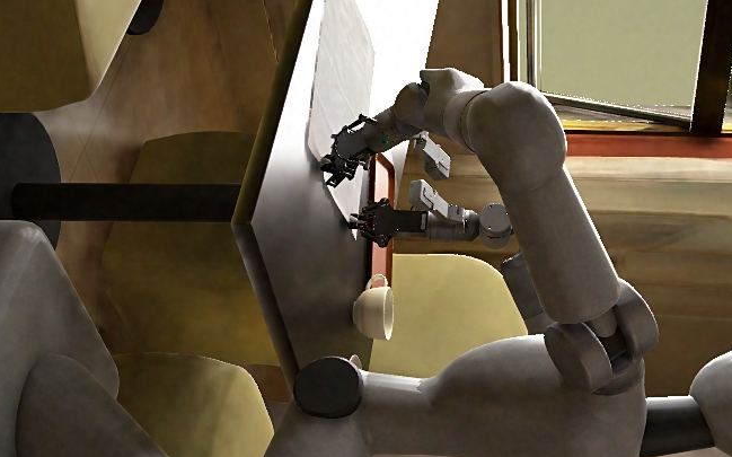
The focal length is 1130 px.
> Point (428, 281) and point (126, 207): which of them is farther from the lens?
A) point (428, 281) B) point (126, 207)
A) point (428, 281)
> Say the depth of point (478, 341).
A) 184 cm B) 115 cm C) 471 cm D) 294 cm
D) 294 cm
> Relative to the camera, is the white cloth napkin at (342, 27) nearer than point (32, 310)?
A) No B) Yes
A) No
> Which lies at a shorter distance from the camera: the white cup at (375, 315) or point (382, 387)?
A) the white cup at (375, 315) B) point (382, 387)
B) point (382, 387)
